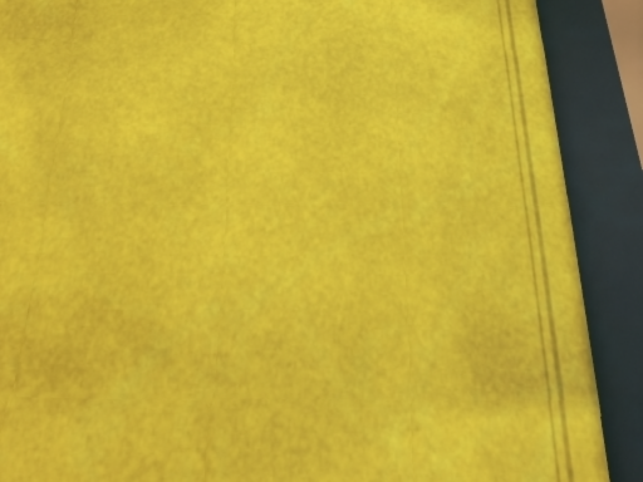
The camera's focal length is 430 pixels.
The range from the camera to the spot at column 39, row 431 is 0.153 m.
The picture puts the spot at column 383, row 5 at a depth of 0.202 m.
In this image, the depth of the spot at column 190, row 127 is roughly 0.184 m.
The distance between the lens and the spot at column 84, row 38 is 0.196 m.
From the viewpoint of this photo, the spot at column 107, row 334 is 0.162 m away.
